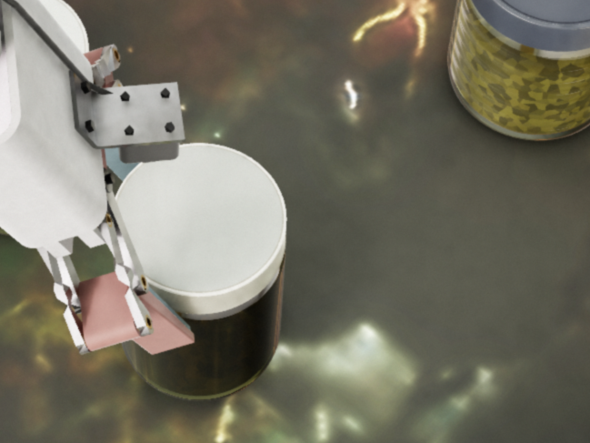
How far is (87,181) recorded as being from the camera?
2.640ft

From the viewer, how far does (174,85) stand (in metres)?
0.834

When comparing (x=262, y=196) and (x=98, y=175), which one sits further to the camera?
(x=262, y=196)

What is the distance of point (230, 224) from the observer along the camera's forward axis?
2.971 ft

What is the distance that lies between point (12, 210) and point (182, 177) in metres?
0.136

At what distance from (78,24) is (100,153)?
15.7cm

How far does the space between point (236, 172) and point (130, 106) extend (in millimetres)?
102

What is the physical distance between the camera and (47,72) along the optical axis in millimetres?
795

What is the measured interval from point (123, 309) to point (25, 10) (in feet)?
0.442

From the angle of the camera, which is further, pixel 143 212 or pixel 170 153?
pixel 143 212

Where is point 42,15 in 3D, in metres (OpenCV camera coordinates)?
(-0.098, -0.079, 0.808)

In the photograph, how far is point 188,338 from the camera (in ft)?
2.972

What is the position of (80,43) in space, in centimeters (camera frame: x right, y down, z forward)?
(-9.9, -8.2, 96.7)

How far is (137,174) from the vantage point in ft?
3.006

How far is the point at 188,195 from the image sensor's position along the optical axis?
91.2cm

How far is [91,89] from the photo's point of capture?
2.717 feet

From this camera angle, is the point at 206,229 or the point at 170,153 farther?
the point at 206,229
